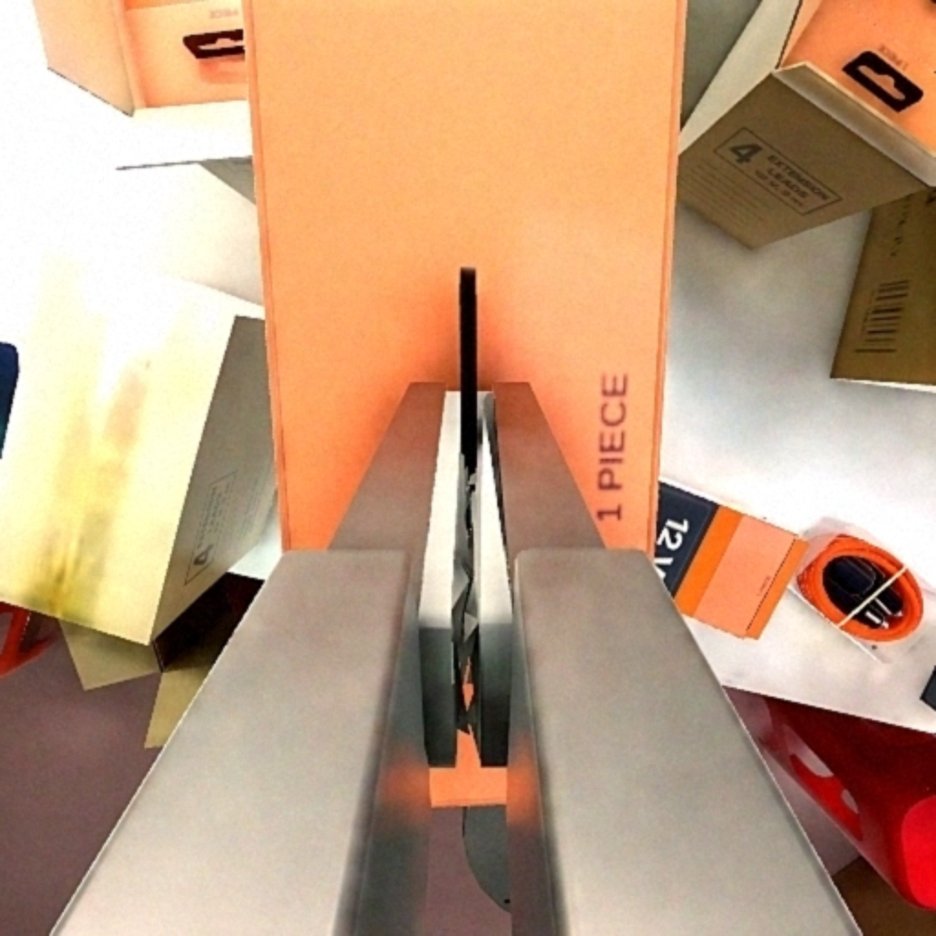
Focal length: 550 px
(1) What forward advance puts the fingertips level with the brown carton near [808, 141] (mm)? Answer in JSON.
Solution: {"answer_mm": 325}
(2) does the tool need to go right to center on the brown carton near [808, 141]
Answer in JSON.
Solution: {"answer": true}
